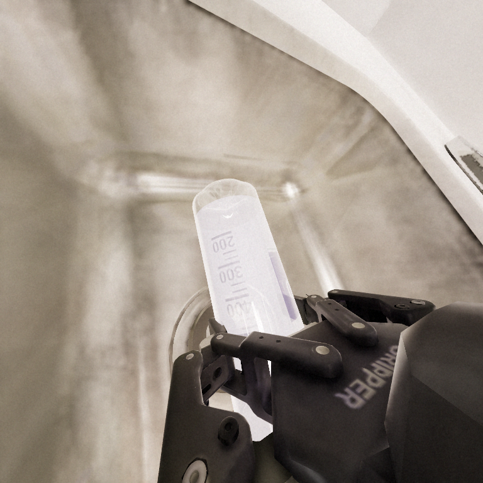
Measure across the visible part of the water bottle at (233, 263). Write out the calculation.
Actual span ~ 6.5 cm
Opposite edges: (205, 274), (276, 249)
Apparent span = sqrt((276 - 205)**2 + (274 - 249)**2) = 75 px
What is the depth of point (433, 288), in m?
0.137
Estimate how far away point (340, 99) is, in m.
0.152
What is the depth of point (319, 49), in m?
0.107
